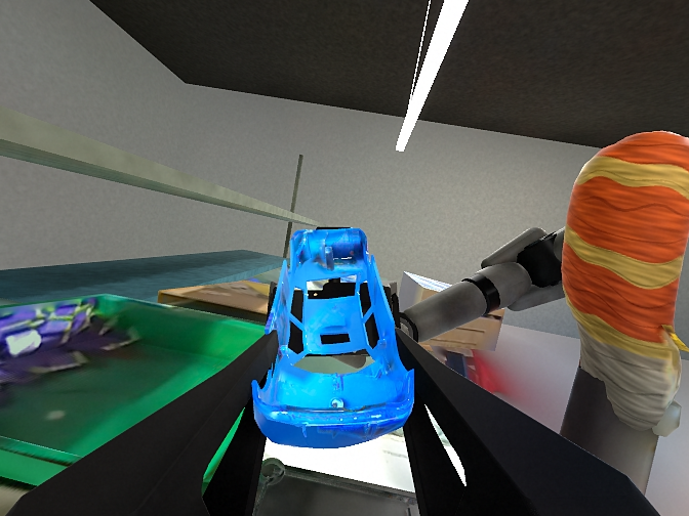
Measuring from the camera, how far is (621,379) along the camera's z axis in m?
0.11

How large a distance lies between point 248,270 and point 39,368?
1.15 meters

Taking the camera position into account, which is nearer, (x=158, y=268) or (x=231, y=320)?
(x=231, y=320)

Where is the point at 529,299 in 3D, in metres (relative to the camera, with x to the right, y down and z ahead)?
(0.283, 0.066, 0.418)

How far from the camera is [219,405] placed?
59 mm

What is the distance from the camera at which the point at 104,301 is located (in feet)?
1.92

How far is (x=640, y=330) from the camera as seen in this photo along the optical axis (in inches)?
4.47

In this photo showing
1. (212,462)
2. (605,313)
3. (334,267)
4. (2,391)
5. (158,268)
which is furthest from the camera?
(158,268)

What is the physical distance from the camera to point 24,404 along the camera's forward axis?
14.45 inches

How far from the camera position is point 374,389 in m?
0.10

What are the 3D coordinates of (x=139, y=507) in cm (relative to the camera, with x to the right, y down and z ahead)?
(-2.8, 3.4, 3.7)

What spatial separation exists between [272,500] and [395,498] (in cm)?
10.3

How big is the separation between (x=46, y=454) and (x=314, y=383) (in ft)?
0.94

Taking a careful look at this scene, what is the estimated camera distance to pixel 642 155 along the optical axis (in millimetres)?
113

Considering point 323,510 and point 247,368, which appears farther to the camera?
point 323,510

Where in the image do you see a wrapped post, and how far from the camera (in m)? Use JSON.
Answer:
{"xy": [634, 184], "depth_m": 0.114}

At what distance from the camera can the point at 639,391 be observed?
11.0cm

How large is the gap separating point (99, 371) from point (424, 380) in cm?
61.5
